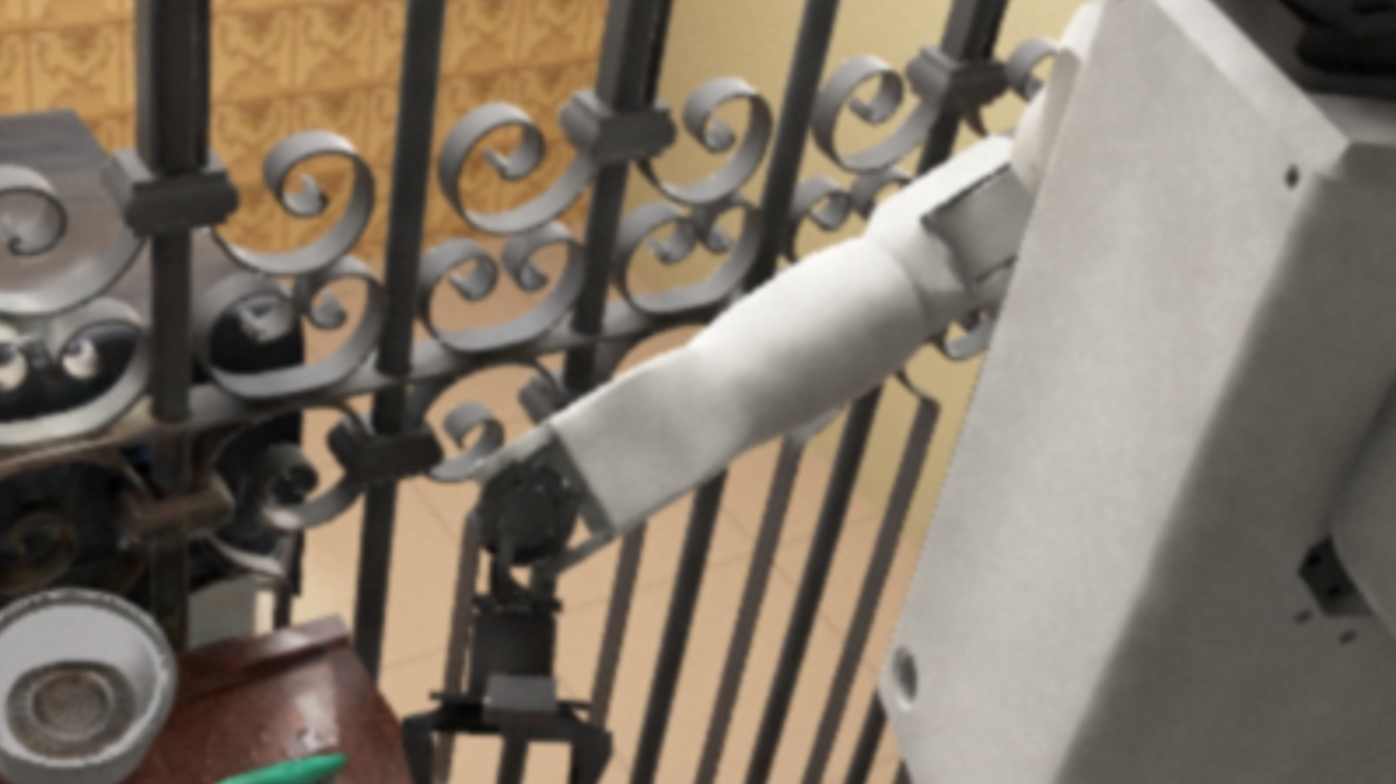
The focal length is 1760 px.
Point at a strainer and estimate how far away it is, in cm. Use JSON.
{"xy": [71, 712], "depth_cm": 114.1}
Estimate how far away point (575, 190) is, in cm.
126.0
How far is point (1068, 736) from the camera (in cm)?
72.7
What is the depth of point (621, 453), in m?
1.17
